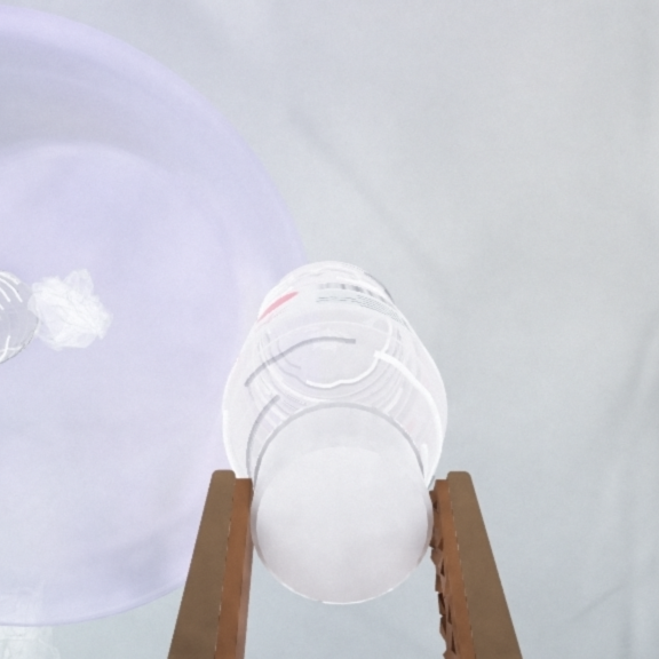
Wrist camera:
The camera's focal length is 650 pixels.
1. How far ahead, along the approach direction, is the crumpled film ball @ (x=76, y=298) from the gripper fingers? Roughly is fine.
0.23 m
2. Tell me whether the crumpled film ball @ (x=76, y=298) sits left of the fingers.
Yes
